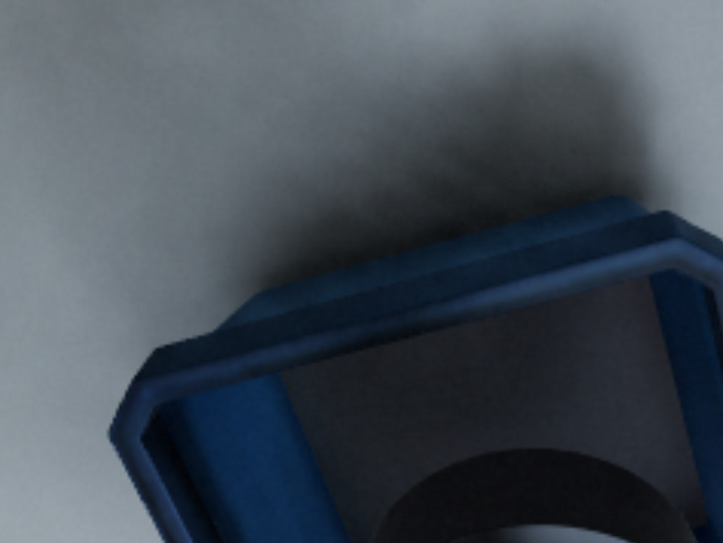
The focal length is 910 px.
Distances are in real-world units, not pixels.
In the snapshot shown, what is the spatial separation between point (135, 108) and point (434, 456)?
105mm

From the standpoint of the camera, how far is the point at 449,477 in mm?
145

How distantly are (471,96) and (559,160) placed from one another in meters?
0.02

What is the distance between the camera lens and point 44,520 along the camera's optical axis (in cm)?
24.9

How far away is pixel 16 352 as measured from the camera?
229 mm

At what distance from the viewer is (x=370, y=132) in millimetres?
196

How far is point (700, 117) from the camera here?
0.606 feet

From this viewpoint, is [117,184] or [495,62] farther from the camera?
[117,184]

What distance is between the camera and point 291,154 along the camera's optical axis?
200 millimetres

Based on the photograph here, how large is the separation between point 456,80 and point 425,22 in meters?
0.01

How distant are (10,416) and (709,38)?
0.608 feet

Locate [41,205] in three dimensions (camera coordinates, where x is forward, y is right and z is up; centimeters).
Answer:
(21.3, -7.0, 1.5)

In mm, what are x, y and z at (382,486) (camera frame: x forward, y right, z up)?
(228, 6, -53)

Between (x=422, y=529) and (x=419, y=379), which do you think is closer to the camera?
(x=422, y=529)

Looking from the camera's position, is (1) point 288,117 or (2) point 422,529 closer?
(2) point 422,529

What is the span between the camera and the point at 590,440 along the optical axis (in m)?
0.22

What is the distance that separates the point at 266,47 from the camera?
0.19 m
